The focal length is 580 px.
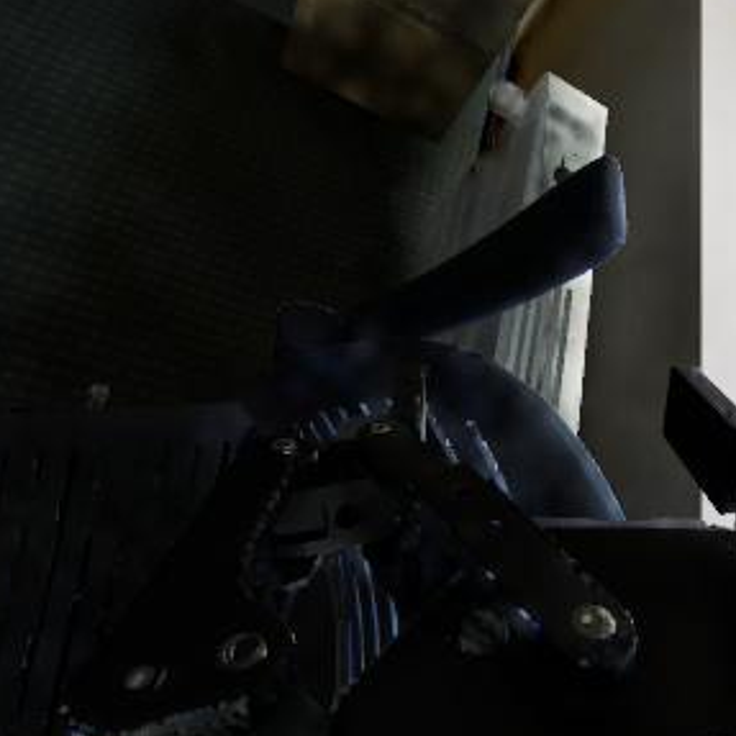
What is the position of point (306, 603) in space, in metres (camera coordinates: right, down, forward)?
(-0.049, 0.235, 0.648)

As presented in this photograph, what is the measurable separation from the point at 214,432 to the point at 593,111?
2.141ft

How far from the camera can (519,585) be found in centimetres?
7.4

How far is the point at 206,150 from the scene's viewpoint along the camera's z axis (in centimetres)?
122.7

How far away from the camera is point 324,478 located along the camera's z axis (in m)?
0.12

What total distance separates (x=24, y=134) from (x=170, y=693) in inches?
51.37

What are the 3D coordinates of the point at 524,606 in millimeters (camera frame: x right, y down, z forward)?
(20, 28, 71)

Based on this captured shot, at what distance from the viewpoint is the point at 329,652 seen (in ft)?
2.07

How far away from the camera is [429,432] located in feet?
1.09

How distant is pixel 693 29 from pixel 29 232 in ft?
3.57

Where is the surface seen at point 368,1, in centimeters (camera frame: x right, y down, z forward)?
(1.5, -69.8, 104.6)

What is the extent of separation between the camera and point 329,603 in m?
0.64

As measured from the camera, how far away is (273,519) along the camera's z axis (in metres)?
0.10

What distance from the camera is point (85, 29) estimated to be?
1223 mm

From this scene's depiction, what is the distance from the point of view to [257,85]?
129.7cm

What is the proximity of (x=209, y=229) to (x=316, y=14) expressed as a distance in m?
0.47
